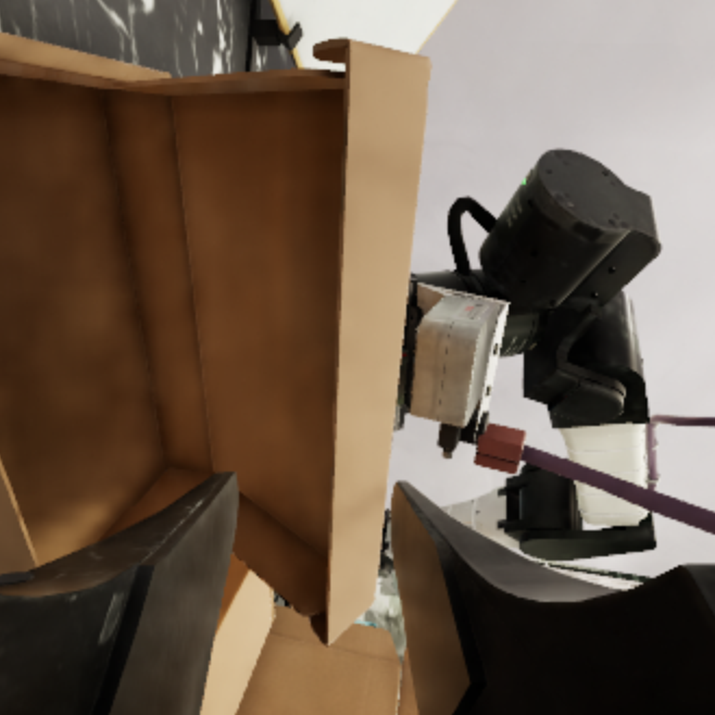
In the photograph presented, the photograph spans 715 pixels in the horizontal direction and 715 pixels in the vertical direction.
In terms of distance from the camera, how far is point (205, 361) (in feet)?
0.853

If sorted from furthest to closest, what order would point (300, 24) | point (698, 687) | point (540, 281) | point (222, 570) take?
point (300, 24)
point (540, 281)
point (222, 570)
point (698, 687)

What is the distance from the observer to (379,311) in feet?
0.493

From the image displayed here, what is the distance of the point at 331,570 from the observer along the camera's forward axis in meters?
0.173

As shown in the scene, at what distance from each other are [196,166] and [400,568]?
0.601 ft

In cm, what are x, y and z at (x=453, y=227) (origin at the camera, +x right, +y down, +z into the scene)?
(5.0, -6.7, 27.9)

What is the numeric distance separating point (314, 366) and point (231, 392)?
0.070 metres

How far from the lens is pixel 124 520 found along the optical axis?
0.248m

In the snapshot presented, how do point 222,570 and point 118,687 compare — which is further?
point 222,570

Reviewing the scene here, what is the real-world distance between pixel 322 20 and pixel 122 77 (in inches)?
10.40

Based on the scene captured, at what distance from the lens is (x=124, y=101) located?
0.224 m

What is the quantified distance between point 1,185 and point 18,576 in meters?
0.158

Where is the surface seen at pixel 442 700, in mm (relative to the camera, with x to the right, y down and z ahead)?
(16, 65, 86)

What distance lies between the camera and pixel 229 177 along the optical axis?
0.206 m

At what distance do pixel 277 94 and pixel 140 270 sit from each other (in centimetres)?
11.8

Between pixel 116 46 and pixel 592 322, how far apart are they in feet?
0.880

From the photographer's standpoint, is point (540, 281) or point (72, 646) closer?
point (72, 646)

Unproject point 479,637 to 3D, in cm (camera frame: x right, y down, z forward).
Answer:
(1.9, 4.5, 7.4)

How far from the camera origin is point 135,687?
0.066 metres

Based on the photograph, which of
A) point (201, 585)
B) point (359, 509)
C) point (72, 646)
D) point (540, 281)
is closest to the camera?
point (72, 646)

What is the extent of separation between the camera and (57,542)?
20.5cm

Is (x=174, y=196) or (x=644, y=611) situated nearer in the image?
(x=644, y=611)

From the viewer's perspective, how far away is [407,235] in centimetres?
15.0
